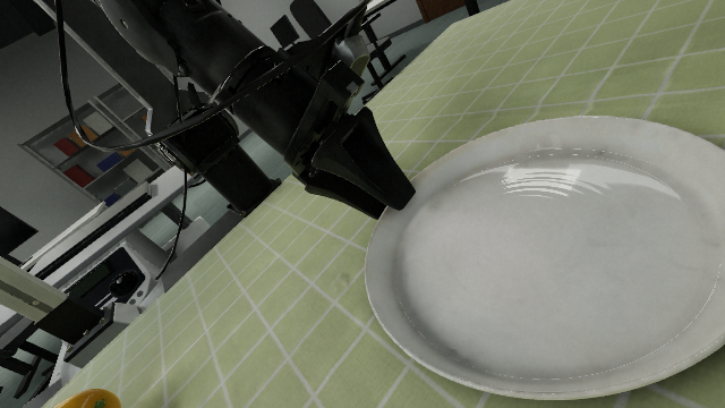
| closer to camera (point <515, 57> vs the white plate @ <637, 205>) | The white plate @ <637, 205>. |
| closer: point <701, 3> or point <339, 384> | Point <339, 384>. |
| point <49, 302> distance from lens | 417 mm. |
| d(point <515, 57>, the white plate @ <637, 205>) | 276 mm. |
